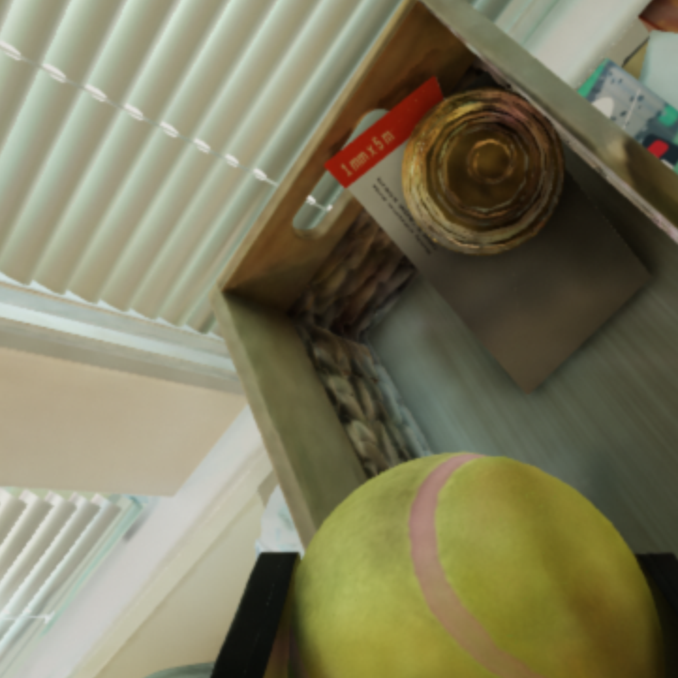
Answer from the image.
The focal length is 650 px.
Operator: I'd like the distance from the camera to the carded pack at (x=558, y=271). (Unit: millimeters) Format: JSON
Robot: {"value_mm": 310}
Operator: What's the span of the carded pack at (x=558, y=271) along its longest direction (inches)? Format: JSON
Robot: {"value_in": 5.5}
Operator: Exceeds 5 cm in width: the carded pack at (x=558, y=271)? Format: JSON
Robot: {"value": true}
